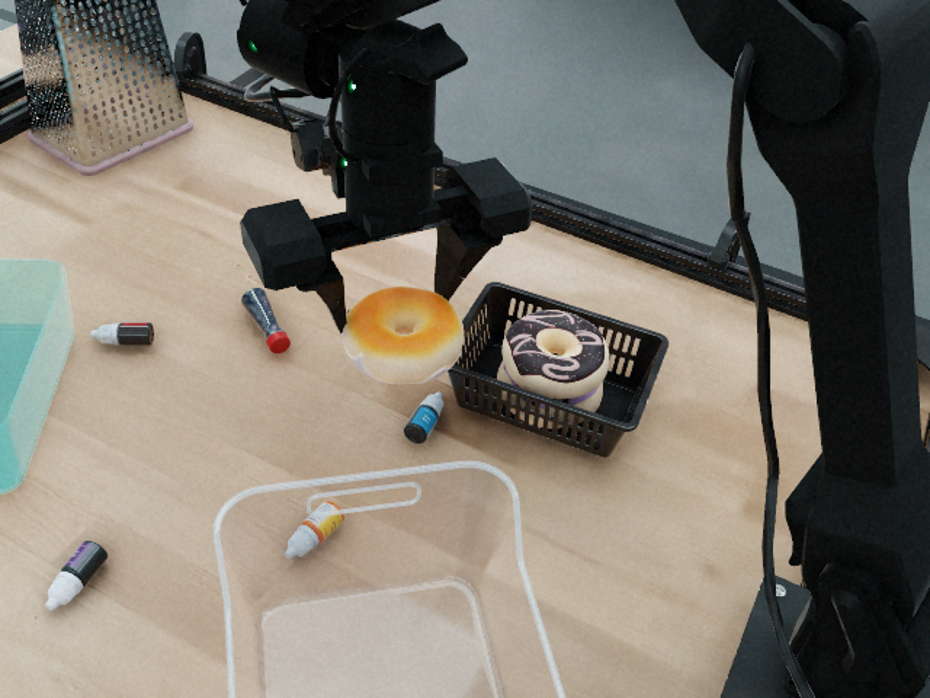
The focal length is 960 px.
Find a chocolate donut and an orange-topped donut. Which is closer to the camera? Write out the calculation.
Chocolate donut: pixel (542, 335), depth ≈ 73.2 cm
Orange-topped donut: pixel (422, 356), depth ≈ 64.4 cm
Depths: 64.4 < 73.2
Closer to the camera: orange-topped donut
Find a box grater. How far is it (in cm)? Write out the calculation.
Pixel: (140, 83)
Opposite edges: (26, 90), (177, 75)
Size in pixels = sqrt((177 - 26)^2 + (90 - 75)^2) = 152 px
True size ≈ 14.4 cm
Depth = focal length * true size / size in pixels = 960 * 14.4 / 152 = 90.9 cm
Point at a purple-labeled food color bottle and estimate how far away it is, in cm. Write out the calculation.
Pixel: (89, 566)
Opposite edges: (75, 575), (98, 545)
Size in pixels = sqrt((98 - 75)^2 + (575 - 545)^2) = 38 px
True size ≈ 2.4 cm
Depth = focal length * true size / size in pixels = 960 * 2.4 / 38 = 60.6 cm
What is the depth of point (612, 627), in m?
0.623
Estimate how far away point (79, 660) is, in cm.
58.0
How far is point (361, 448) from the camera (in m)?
0.717
